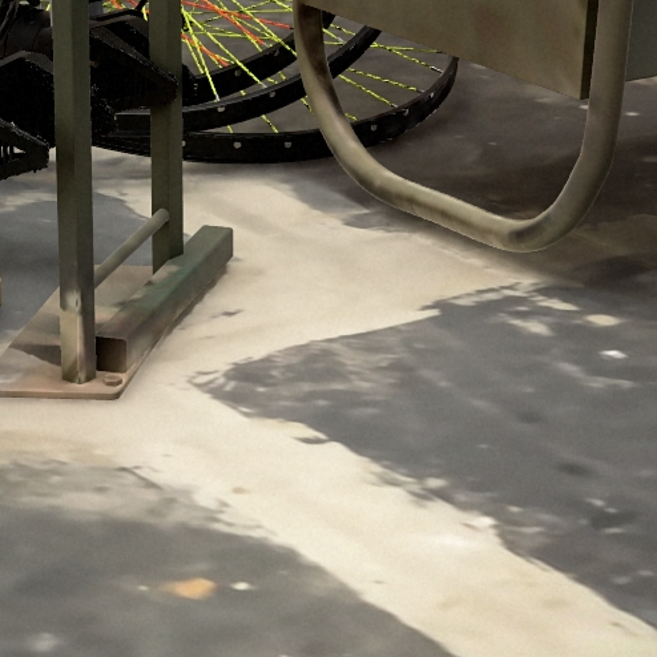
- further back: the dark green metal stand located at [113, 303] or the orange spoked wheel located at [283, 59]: the orange spoked wheel
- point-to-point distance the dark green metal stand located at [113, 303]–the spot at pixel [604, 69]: 0.40 m
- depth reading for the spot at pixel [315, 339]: 1.84 m
